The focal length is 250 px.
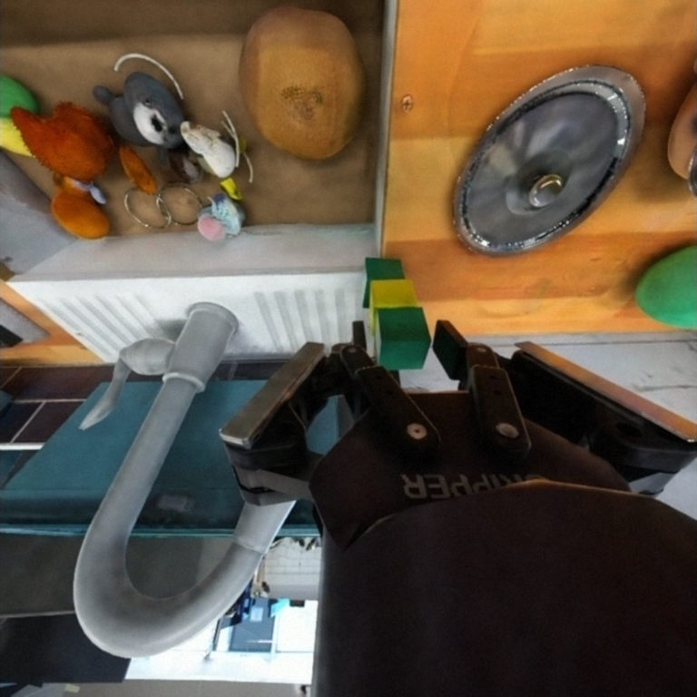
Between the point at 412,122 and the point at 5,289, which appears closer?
the point at 412,122

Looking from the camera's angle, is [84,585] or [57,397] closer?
[84,585]

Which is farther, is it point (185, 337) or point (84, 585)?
point (185, 337)

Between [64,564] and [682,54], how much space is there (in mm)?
627

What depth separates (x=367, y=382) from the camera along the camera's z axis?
9.1 cm

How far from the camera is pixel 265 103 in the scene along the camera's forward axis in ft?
0.506

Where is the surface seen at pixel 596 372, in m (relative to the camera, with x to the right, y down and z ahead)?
(0.235, 0.023, 0.241)

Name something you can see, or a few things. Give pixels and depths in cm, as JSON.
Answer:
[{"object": "grey faucet spout", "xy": [175, 617], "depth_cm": 11.7}, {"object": "orange brown plush toy", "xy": [69, 144], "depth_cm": 17.8}, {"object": "silver pot lid", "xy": [508, 200], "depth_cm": 16.6}, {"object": "grey plush toy", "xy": [156, 113], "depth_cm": 17.6}, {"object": "grey faucet lever", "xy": [151, 353], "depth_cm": 20.9}, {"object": "green cube", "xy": [409, 324], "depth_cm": 15.4}]

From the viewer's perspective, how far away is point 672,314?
188 millimetres

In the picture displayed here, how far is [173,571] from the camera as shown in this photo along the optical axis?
1.053 feet

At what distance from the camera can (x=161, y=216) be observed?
26.9 centimetres

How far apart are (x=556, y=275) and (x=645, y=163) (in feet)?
0.260

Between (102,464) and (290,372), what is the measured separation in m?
0.207

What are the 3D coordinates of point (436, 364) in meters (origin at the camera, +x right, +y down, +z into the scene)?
(0.087, 0.016, 0.253)

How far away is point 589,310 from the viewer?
0.809 ft

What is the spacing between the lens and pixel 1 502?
17.7 centimetres

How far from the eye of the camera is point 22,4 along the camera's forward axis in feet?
0.525

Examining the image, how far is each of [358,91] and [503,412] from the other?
0.203m
